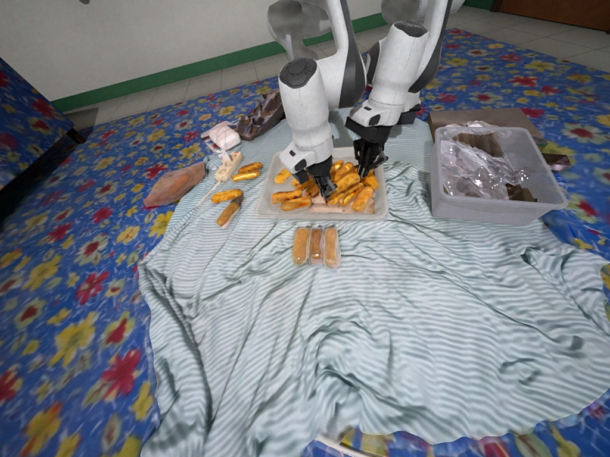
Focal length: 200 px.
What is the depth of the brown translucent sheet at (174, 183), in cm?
88.9
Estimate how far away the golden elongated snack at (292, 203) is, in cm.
70.9
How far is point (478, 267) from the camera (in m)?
0.504
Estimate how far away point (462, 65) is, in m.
1.173
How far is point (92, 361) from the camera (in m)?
0.535
